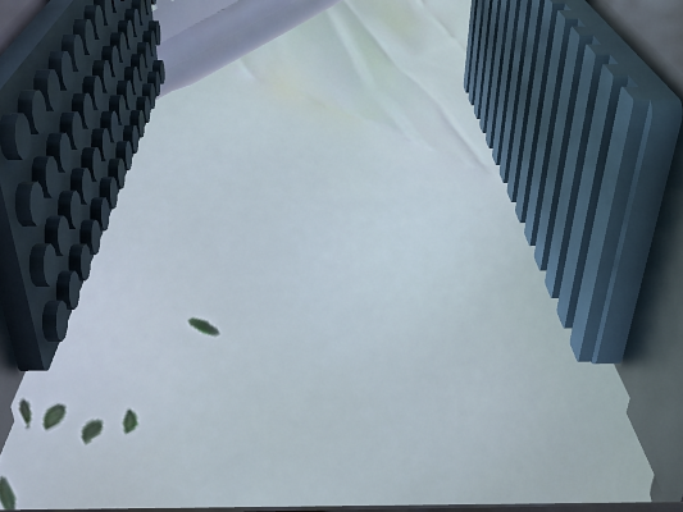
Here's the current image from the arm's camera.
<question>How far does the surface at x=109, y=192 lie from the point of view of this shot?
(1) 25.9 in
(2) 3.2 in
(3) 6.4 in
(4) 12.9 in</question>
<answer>(2) 3.2 in</answer>
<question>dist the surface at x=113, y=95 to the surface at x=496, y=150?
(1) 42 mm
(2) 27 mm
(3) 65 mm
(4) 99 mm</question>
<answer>(1) 42 mm</answer>
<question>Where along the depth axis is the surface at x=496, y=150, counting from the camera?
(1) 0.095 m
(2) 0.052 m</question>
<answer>(1) 0.095 m</answer>
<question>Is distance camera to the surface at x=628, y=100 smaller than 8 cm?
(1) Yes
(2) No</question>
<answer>(1) Yes</answer>
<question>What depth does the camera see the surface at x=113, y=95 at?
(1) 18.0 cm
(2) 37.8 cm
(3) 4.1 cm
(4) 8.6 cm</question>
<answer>(4) 8.6 cm</answer>
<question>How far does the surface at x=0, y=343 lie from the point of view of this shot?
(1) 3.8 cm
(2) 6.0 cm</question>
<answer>(2) 6.0 cm</answer>
